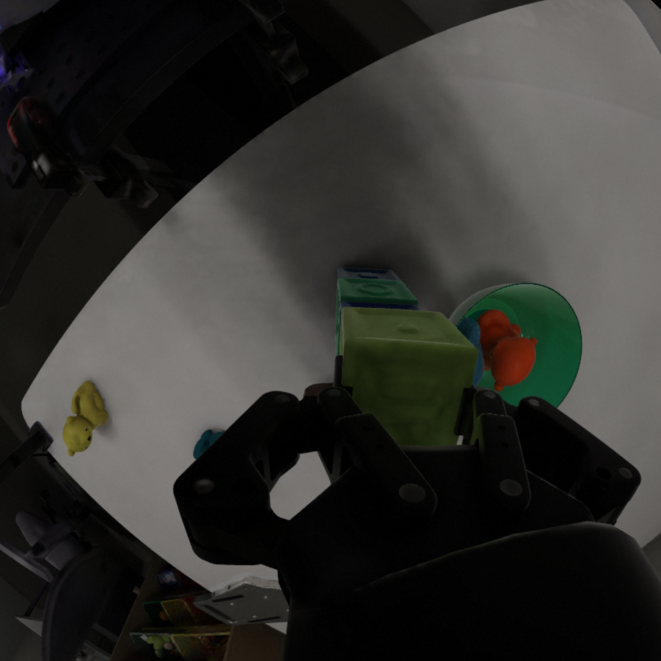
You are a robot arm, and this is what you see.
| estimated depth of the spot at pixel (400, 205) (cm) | 30.8 |
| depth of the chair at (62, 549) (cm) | 82.3 |
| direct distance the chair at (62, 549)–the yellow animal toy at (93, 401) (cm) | 115.7 |
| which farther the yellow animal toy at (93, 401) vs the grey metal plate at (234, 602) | grey metal plate |
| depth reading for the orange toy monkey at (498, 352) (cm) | 28.4 |
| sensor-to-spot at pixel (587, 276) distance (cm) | 32.0 |
